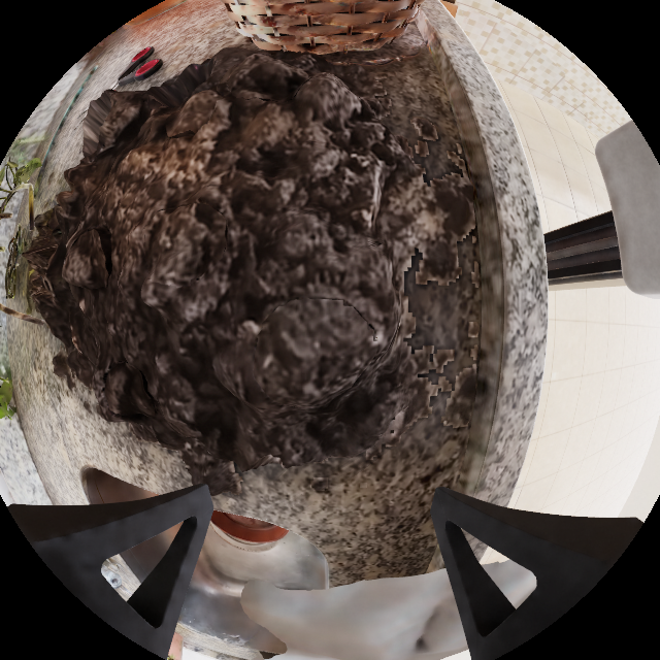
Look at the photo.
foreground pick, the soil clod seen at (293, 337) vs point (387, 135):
soil clod seen at (293, 337)
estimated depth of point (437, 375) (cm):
13.1
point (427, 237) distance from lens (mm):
125
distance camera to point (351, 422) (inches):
4.8
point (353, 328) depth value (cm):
9.0
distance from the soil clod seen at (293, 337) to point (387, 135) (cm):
11.7
